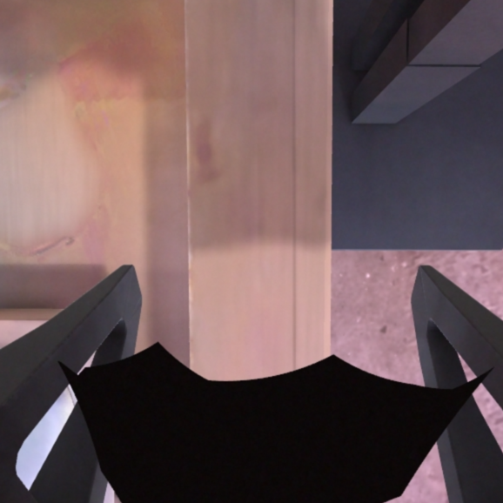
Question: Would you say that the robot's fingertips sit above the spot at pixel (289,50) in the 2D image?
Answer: No.

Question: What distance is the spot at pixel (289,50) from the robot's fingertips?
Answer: My estimate: 8.1 centimetres.

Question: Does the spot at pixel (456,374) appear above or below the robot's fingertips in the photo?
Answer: The spot at pixel (456,374) appears below the robot's fingertips in the photo.

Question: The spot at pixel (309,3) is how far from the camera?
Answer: The depth is 15.9 centimetres.

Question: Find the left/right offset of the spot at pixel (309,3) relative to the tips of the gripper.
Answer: 1.1 centimetres to the right to line up with the spot at pixel (309,3).

